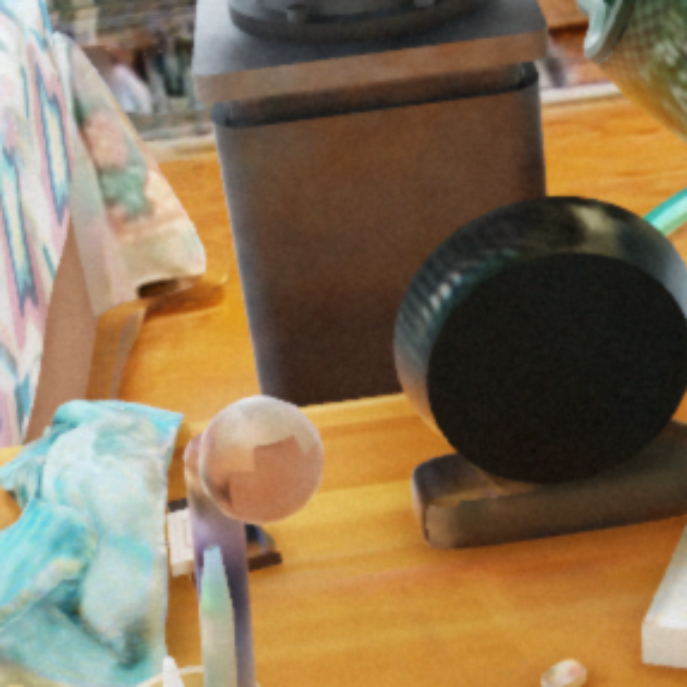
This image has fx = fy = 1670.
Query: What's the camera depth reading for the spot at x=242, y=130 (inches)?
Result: 31.5 inches
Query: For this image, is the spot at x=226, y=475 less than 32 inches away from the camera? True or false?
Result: True
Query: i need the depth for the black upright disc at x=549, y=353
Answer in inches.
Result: 22.9 inches
